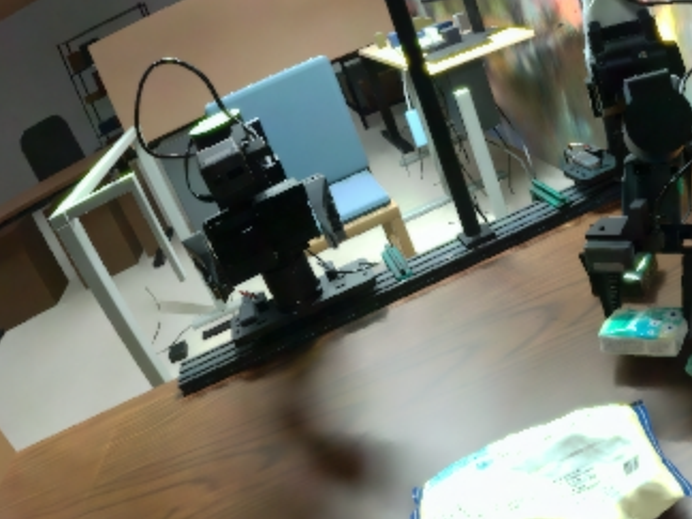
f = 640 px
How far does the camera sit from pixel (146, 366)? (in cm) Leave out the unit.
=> 157.0
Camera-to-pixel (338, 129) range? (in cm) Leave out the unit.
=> 211.3
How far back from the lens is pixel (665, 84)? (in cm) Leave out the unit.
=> 43.5
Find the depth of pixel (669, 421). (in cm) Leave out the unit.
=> 45.6
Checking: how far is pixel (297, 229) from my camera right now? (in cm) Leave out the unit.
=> 60.9
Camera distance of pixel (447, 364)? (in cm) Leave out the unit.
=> 65.5
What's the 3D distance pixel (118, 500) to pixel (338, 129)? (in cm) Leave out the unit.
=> 162.4
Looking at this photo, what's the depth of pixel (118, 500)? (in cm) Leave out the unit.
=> 67.2
